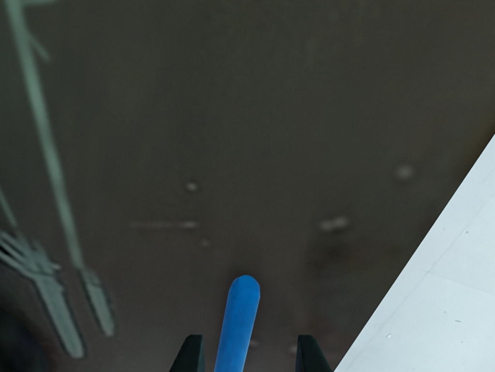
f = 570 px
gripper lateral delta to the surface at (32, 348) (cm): left: 5.3
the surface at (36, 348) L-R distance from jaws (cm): left: 5.2
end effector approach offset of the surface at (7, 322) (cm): 0.9
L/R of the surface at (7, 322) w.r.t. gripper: left
